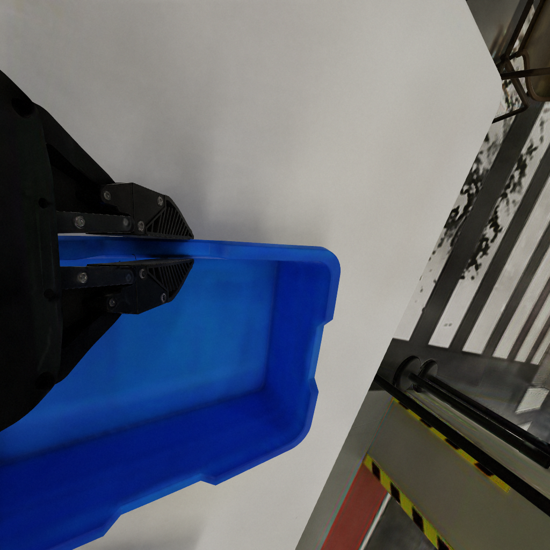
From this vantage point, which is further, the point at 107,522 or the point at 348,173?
the point at 348,173

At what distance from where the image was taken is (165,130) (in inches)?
8.32

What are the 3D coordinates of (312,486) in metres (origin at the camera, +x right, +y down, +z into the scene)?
(0.074, 0.413, 0.497)

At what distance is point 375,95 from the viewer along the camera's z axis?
30.1 centimetres

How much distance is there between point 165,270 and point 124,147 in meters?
0.124

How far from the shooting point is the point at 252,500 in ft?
1.366

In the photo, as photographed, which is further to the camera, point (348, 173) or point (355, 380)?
point (355, 380)

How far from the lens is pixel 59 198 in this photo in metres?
0.095

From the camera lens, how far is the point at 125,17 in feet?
0.591

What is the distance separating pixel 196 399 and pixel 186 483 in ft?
0.257

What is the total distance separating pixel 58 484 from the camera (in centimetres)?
21.7

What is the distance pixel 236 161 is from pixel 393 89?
0.743 ft

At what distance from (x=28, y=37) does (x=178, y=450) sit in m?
0.349

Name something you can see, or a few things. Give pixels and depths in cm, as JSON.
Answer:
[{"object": "brown armchair", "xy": [537, 44], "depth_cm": 97.7}]

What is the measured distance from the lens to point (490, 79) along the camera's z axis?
0.394 meters

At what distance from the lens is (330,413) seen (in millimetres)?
451

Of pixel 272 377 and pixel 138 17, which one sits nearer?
pixel 138 17

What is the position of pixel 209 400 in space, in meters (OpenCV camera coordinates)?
(-0.081, 0.154, 0.311)
